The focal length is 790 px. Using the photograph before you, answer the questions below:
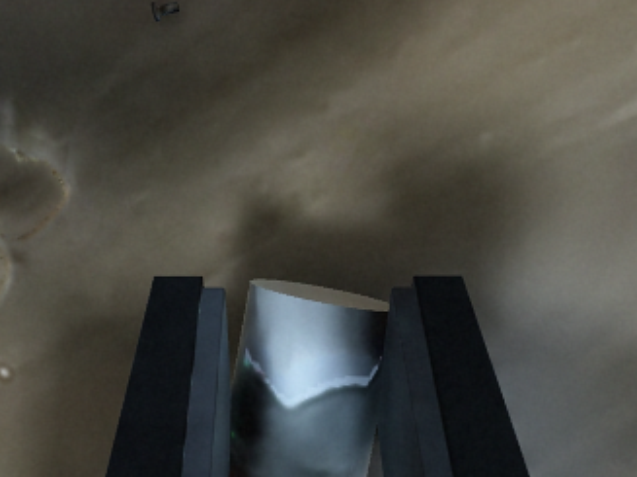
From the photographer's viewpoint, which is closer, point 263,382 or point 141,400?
point 141,400

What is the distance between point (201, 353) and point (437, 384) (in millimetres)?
28

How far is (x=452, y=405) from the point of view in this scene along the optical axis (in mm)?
89

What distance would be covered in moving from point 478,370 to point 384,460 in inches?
1.03

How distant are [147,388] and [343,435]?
0.110 ft

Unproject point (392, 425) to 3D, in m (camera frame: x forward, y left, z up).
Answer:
(0.104, -0.010, -0.025)

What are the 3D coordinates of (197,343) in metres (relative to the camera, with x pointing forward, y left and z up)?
(0.096, 0.015, -0.013)

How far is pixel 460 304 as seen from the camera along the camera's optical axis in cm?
10.2

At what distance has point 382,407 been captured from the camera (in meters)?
0.114

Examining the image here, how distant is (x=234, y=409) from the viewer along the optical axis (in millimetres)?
115

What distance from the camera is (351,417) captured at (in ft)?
0.364

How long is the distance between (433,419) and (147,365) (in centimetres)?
3.4

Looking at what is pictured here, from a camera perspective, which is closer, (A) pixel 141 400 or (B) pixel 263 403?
(A) pixel 141 400

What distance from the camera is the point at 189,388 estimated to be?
0.294 feet

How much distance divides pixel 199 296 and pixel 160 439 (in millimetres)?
23

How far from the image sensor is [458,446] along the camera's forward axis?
0.084 meters

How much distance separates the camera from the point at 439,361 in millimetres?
94

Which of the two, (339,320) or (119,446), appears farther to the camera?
(339,320)

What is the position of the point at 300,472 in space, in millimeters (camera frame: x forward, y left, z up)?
(109, 2, -33)

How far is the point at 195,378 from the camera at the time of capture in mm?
91
